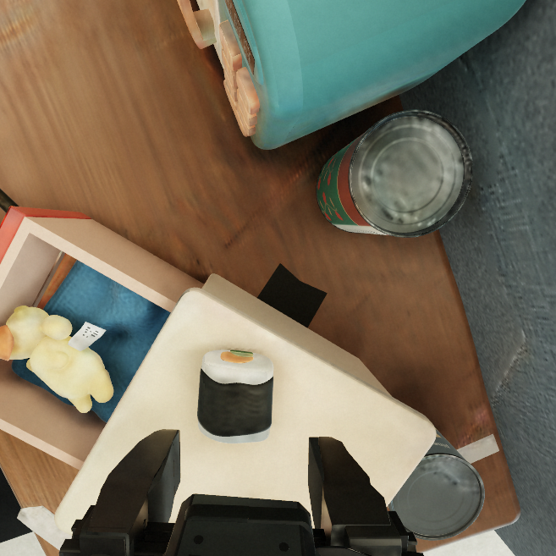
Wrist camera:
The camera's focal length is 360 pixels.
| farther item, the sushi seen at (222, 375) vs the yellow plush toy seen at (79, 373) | yellow plush toy |
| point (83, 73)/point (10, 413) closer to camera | point (10, 413) |
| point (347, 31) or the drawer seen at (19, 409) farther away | drawer seen at (19, 409) |
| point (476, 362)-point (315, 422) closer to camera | point (315, 422) |
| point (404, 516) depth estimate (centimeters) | 25.4 |
